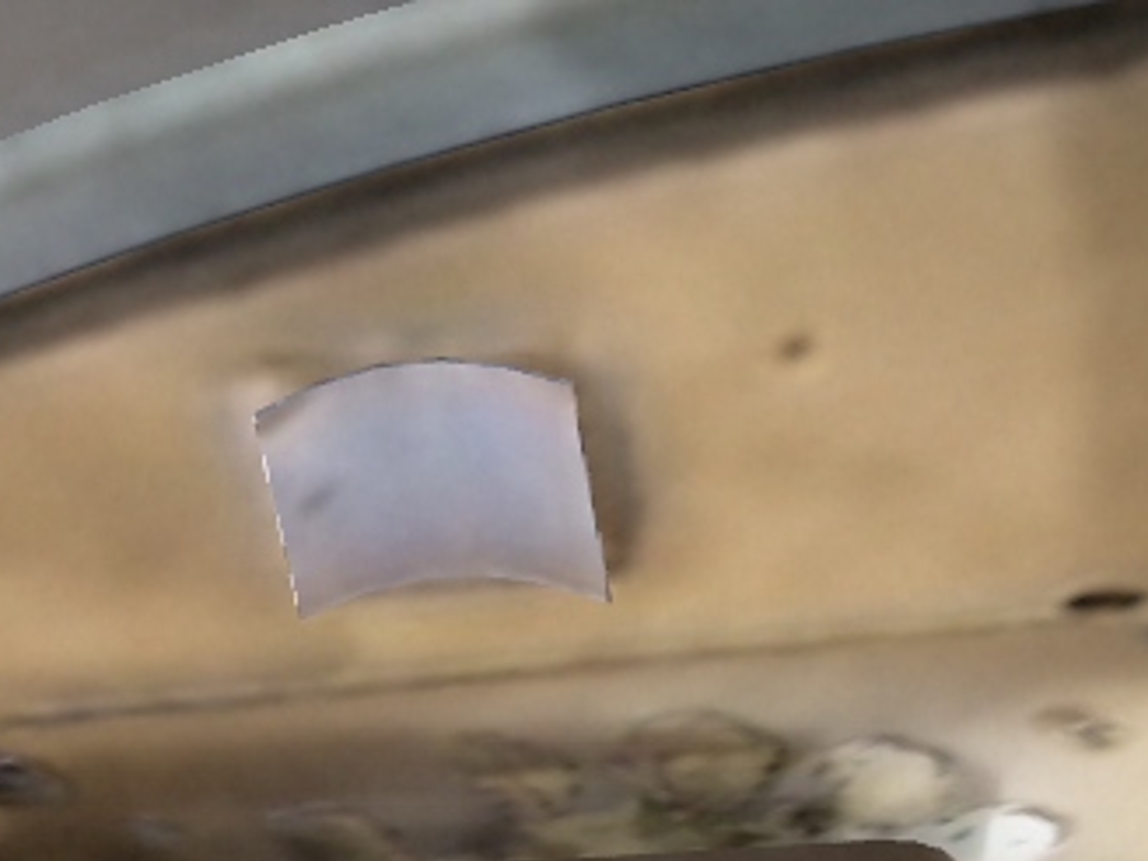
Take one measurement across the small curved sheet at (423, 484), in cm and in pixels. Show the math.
True size ≈ 1.4 cm
Edge pixels: (270, 493), (587, 475)
Size in pixels = √((587 − 270)² + (493 − 475)²) = 318 px
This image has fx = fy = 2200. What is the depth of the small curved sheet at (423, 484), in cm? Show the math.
Depth = focal length × true size ÷ size in pixels = 2200 × 1.4 ÷ 318 = 9.7 cm
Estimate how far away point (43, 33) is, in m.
0.087
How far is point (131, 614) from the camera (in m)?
0.112
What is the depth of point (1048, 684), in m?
0.123
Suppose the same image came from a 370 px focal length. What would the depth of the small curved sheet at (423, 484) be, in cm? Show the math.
Depth = focal length × true size ÷ size in pixels = 370 × 1.4 ÷ 318 = 1.6 cm
